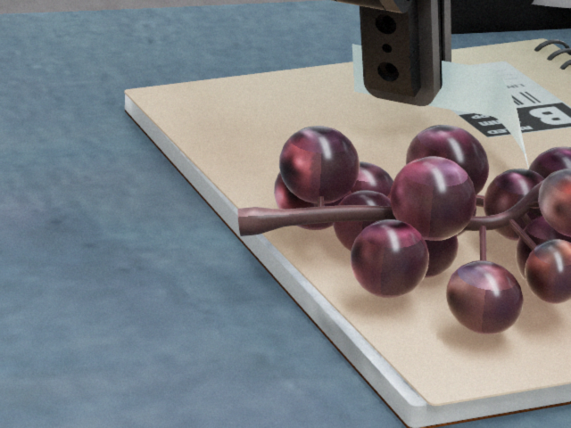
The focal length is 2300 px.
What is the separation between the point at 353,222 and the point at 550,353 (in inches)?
2.53

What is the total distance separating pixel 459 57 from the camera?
739 mm

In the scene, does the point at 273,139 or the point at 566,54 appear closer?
the point at 273,139

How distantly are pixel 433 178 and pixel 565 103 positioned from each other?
0.15 metres

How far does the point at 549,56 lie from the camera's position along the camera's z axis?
742mm

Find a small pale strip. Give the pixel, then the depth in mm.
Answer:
[485, 94], 662 mm

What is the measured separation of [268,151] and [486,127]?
0.07m

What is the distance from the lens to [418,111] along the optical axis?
69.6cm

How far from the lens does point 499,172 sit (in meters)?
0.66

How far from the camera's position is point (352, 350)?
0.56m

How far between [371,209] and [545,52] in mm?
187

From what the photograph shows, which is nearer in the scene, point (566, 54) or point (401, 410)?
point (401, 410)

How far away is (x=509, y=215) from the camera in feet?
1.89

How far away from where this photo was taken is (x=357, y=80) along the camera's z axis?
67.8 cm

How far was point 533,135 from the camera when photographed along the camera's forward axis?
2.240ft

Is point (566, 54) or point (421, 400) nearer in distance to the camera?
point (421, 400)

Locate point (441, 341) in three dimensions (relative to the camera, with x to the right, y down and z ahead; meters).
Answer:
(0.038, 0.031, 0.559)

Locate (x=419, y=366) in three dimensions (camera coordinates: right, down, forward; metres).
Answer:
(0.032, 0.036, 0.547)
